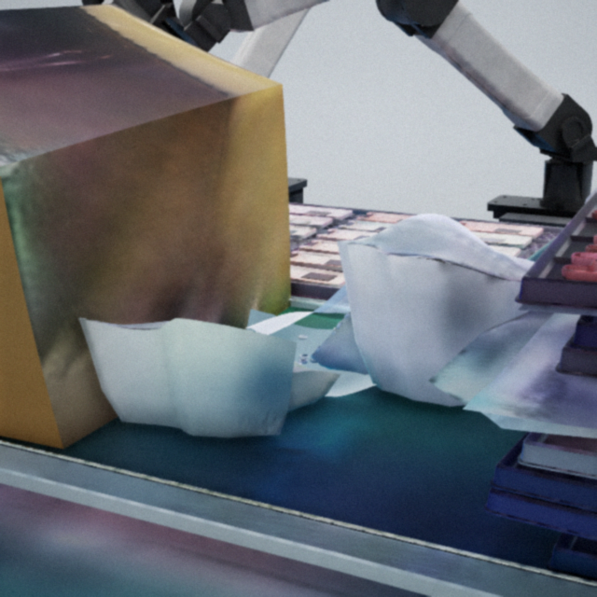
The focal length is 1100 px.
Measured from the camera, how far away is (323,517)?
2.178 ft

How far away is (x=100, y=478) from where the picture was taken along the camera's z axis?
2.284 feet

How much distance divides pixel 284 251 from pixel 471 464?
1.239 ft

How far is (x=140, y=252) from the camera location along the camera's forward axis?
2.733 feet

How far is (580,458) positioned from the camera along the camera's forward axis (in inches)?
23.08

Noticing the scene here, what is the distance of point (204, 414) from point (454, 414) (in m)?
0.188

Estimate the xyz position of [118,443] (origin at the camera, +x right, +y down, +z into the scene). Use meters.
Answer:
(-0.126, 0.101, 0.772)

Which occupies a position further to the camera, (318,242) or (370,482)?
(318,242)

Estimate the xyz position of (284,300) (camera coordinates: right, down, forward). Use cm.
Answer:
(-1.4, 0.2, 106.5)

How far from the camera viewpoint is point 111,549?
62.9cm

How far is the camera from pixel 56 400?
754 millimetres

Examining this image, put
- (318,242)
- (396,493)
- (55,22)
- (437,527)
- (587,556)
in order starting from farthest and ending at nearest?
(318,242), (55,22), (396,493), (437,527), (587,556)

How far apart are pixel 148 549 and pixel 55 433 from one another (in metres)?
0.162

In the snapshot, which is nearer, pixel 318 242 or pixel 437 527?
pixel 437 527

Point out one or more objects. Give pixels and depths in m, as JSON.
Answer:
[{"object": "crumpled plastic film", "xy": [213, 389], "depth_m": 0.747}, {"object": "stacked tray", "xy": [580, 340], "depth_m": 0.542}]

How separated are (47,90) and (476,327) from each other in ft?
1.184

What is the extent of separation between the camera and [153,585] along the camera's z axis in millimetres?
592

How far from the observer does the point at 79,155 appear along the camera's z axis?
76.0cm
